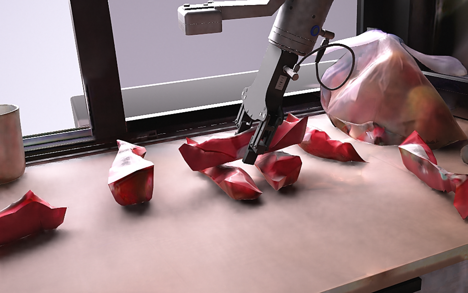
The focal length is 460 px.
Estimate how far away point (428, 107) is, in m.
0.669
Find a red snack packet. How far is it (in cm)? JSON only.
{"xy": [24, 218], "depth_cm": 49.4}
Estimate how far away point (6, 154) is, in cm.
64.6
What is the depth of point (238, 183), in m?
0.544
